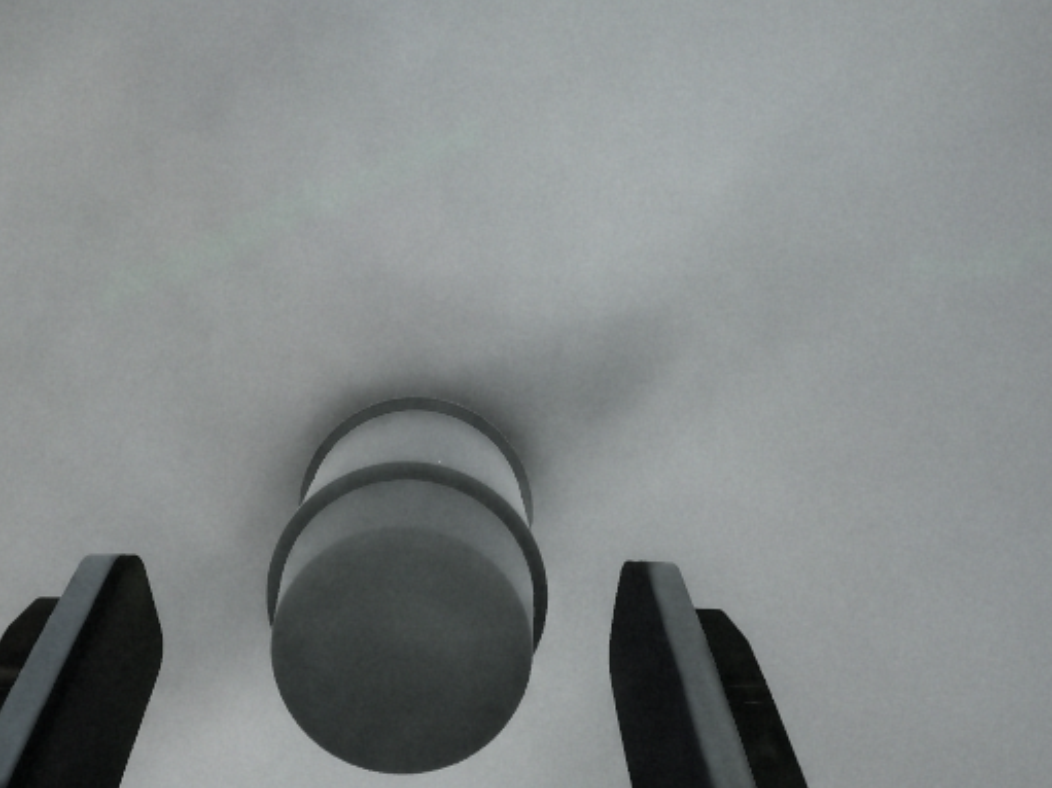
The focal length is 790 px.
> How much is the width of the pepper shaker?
36 mm
